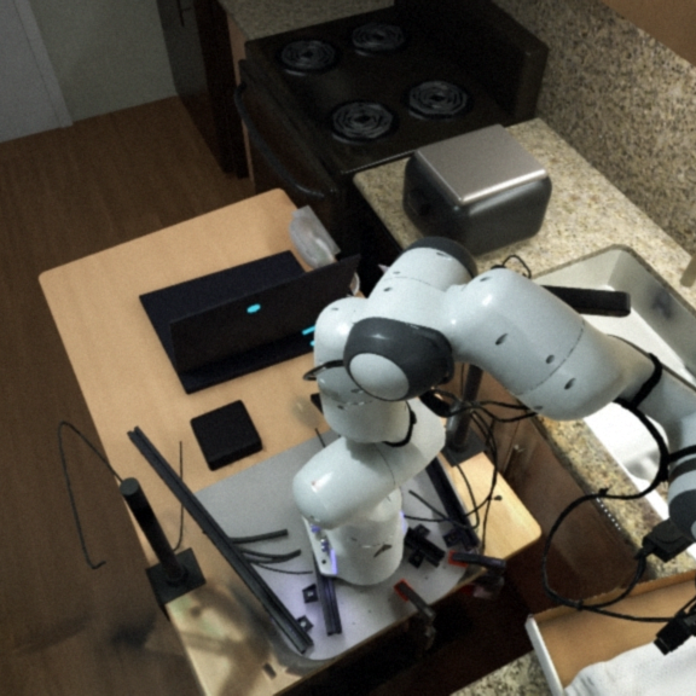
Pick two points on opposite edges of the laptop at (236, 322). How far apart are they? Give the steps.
True size ≈ 46.3 cm
Edge pixels: (162, 345), (349, 288)
Size in the image = sqrt((349 - 162)^2 + (345 - 288)^2) = 195 px
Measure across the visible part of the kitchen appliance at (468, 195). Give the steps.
True size ≈ 34.3 cm
Edge pixels: (406, 215), (547, 172)
Size in the image = sqrt((547 - 406)^2 + (215 - 172)^2) = 147 px
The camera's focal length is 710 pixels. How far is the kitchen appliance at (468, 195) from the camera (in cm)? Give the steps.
Distance = focal length * true size / size in the image = 710 * 34.3 / 147 = 165.7 cm
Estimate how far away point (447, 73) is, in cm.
220.4
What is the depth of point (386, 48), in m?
2.277
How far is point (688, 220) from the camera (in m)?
1.694
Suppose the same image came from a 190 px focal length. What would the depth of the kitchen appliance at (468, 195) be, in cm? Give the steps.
Distance = focal length * true size / size in the image = 190 * 34.3 / 147 = 44.3 cm
